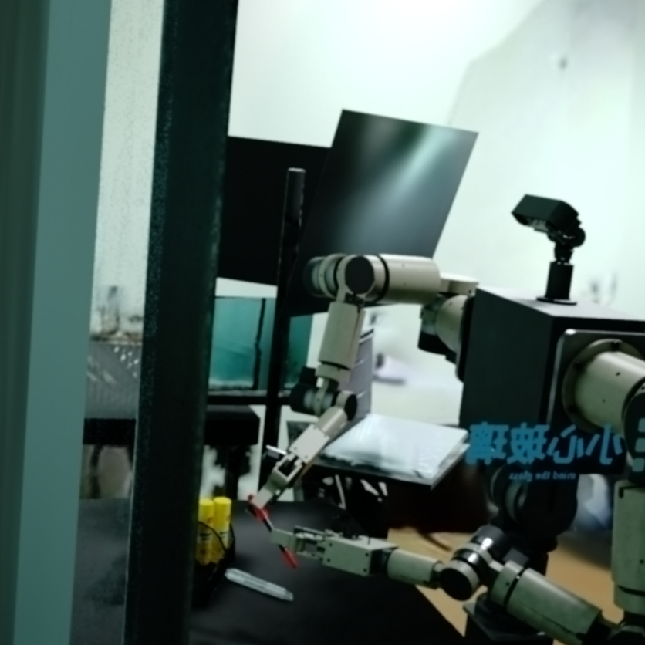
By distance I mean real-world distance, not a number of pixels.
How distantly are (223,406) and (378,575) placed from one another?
1.183 metres

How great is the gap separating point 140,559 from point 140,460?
0.325 ft

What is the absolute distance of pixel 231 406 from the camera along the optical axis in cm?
313.1

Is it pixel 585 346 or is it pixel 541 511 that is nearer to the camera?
pixel 585 346

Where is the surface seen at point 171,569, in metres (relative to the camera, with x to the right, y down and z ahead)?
(-0.145, 0.238, 1.052)

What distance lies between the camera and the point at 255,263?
9.497ft

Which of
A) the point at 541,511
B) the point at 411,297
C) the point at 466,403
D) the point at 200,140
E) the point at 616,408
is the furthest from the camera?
the point at 411,297

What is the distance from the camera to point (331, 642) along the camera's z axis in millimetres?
1742

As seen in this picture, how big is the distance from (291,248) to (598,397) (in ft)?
3.816

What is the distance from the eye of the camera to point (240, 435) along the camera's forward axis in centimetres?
299.4

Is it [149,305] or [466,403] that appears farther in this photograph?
[466,403]

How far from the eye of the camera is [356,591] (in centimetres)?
194.8

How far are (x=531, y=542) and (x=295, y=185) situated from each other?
1.111 meters

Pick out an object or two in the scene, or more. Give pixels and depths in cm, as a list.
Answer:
- black mesh pen holder (223,562): 194.1 cm
- white rectangular slab (370,443): 252.1 cm

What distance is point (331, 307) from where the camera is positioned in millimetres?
2054

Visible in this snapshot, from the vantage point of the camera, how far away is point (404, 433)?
2640 mm

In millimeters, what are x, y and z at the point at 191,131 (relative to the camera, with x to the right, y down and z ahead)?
(-117, -171, 977)

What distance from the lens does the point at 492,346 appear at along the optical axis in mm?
1933
